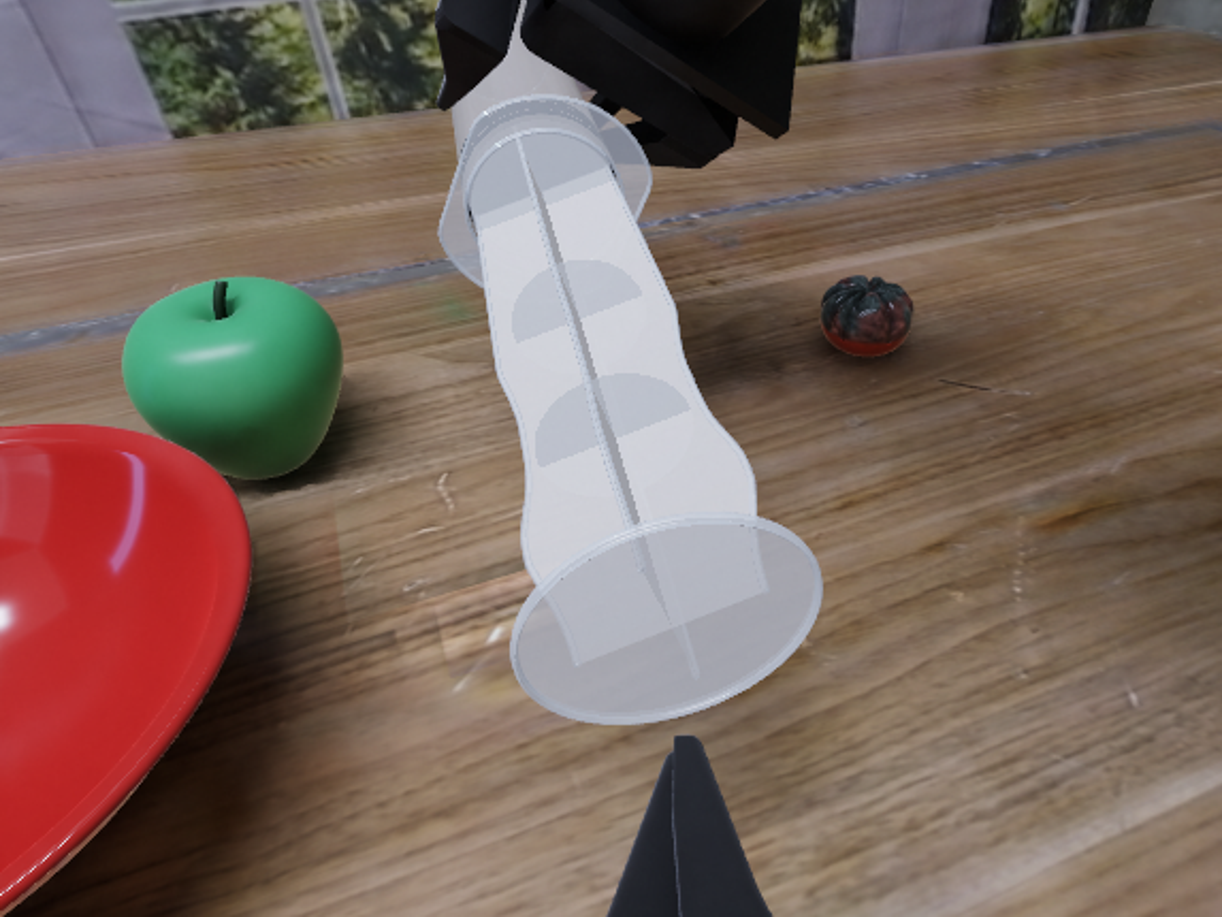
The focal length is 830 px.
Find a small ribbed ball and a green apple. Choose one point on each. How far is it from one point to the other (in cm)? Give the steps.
Small ribbed ball: pixel (849, 306), depth ~ 35.7 cm
Green apple: pixel (284, 350), depth ~ 27.2 cm
Gap in the image plane ~ 20.4 cm
Depth gap = 35.7 - 27.2 = 8.5 cm
Distance = sqrt(gap in the image plane**2 + depth gap**2) = sqrt(20.4**2 + 8.5**2) = 22.1 cm
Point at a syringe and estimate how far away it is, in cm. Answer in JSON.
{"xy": [670, 617], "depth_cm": 12.8}
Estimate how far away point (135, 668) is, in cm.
22.1
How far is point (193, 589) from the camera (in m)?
0.220
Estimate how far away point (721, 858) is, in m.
0.083
